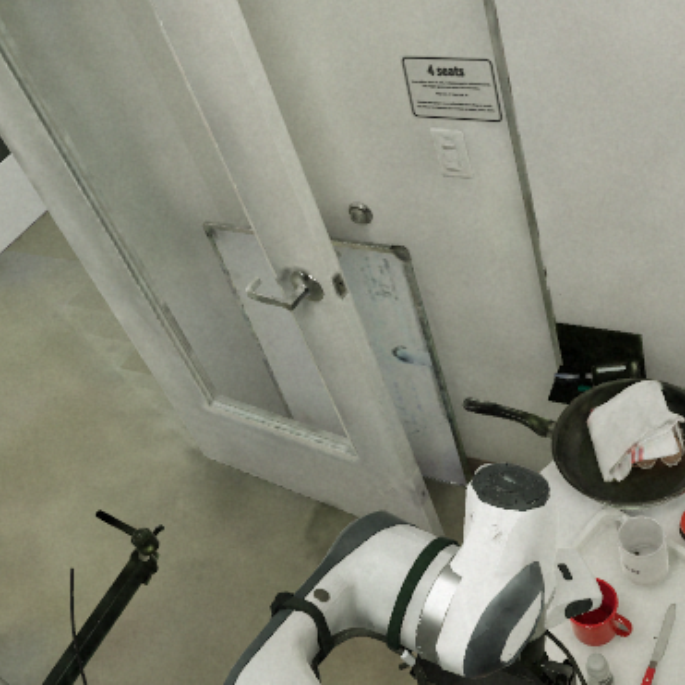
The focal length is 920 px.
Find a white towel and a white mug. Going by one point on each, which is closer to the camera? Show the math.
White towel: at (617, 429), depth: about 177.0 cm
White mug: at (648, 534), depth: about 160.8 cm
Compare the depths: 160.8 < 177.0
Closer to the camera: white mug
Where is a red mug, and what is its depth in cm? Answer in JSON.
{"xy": [600, 637], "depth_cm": 150.5}
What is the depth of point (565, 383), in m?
2.158
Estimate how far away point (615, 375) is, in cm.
202.5
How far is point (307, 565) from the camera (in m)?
2.653
